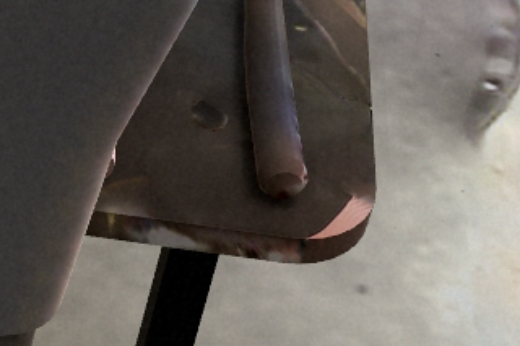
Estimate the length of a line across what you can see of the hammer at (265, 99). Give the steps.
Real size ≈ 3.4 cm
Edges: (247, 102), (294, 95)
Size in the image = √((294 - 247)² + (102 - 95)²) = 48 px
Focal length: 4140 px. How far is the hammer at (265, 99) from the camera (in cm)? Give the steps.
Depth = focal length × real size / size in the image = 4140 × 3.4 / 48 = 293.2 cm
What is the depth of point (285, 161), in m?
2.920
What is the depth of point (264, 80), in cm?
298.4
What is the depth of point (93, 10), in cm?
242.6
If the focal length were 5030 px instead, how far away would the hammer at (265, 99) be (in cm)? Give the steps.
Depth = focal length × real size / size in the image = 5030 × 3.4 / 48 = 356.3 cm
